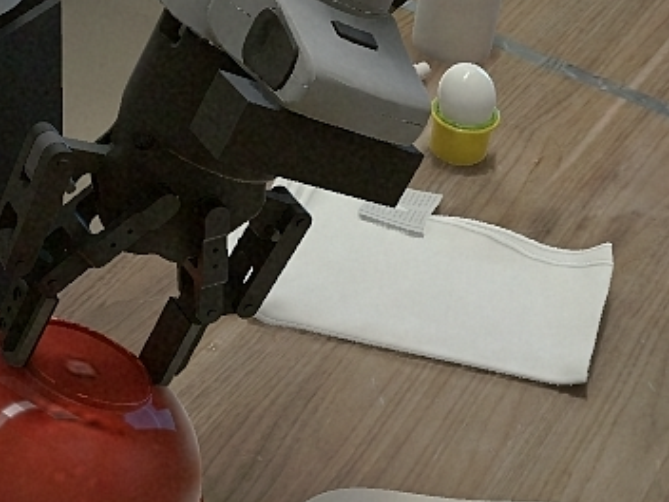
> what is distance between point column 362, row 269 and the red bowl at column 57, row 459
0.432 m.
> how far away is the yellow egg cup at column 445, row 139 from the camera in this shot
1.106 m.
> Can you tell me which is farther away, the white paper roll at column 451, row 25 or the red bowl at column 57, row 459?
The white paper roll.
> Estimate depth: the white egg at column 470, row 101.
1.080 m.
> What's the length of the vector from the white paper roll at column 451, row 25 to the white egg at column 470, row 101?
0.148 m.
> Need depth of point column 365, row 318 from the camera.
0.963 m.
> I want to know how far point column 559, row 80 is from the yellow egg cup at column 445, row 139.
0.174 m.
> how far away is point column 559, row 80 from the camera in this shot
1.230 m.
